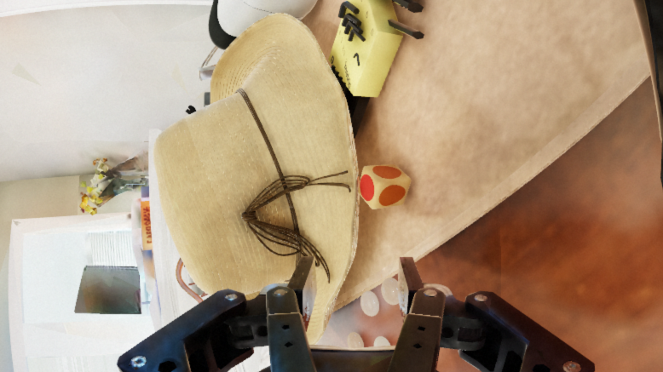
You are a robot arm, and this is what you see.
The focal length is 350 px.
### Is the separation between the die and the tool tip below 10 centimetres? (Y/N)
Y

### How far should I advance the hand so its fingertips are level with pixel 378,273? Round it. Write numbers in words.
Seven centimetres

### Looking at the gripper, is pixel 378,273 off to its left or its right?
Right

